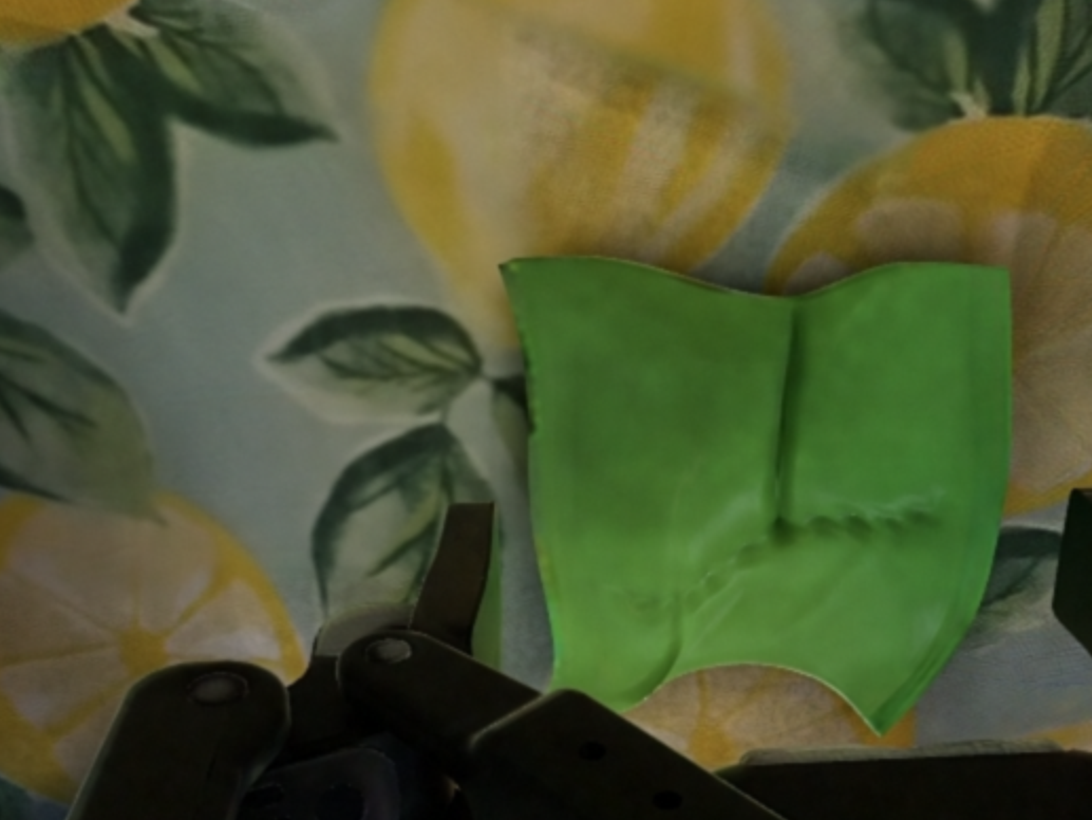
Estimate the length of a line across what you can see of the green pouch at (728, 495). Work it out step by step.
Real size ≈ 8.3 cm
Endpoints: (530, 492), (1004, 501)
Apparent size = √((1004 - 530)² + (501 - 492)²) = 474 px
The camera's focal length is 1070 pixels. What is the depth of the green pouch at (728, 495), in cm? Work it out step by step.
Distance = focal length × real size / apparent size = 1070 × 8.3 / 474 = 18.7 cm
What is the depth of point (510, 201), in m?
0.18
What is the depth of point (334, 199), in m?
0.18
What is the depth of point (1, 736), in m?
0.21
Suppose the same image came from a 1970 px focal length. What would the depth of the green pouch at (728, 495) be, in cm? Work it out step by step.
Distance = focal length × real size / apparent size = 1970 × 8.3 / 474 = 34.5 cm
